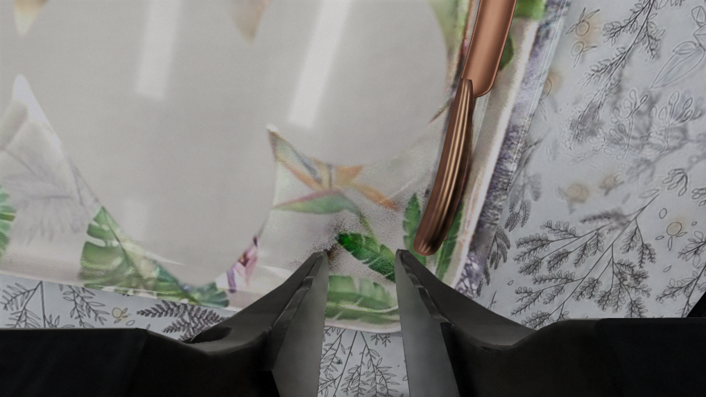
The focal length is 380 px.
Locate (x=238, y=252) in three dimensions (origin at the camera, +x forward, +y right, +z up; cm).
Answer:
(23.4, -7.0, -3.3)

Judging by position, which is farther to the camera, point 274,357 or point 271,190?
point 271,190

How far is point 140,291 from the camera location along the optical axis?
0.226 meters

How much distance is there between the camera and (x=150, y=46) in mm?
197

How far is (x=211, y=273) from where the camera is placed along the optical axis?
0.234 m

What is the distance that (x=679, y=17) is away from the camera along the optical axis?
0.641 feet

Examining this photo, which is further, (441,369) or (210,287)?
(210,287)

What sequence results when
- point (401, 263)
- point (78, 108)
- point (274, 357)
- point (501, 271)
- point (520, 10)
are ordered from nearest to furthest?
1. point (274, 357)
2. point (401, 263)
3. point (520, 10)
4. point (78, 108)
5. point (501, 271)

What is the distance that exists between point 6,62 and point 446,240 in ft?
0.848

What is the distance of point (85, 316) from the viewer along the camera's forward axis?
0.258 m

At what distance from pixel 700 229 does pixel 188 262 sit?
31.5 centimetres

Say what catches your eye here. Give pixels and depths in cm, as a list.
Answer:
- brown utensil [485,52]: 19.2 cm

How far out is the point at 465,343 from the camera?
66mm

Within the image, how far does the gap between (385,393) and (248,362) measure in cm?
24.7

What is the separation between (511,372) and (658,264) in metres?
0.260

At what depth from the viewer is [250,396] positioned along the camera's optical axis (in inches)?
2.49

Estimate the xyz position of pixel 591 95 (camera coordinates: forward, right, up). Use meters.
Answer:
(0.208, 0.131, 0.056)

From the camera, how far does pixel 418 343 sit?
10.1cm
